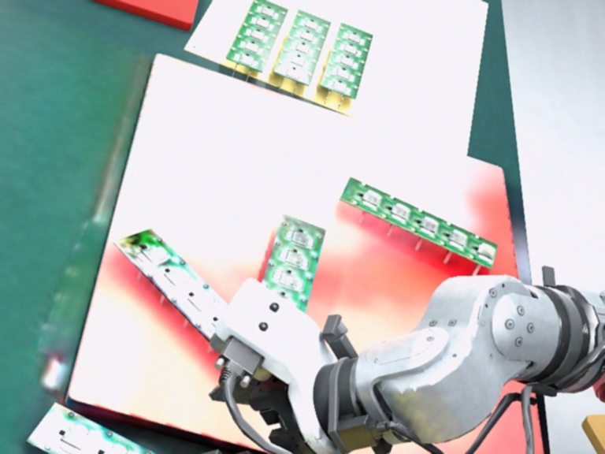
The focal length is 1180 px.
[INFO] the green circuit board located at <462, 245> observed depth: 1.10 m
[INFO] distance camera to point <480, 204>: 1.21 m
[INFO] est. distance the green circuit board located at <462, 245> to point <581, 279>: 1.48 m
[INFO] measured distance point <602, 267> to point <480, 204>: 1.43 m
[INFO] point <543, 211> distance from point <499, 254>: 1.54 m
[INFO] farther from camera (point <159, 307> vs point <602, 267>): point <602, 267>
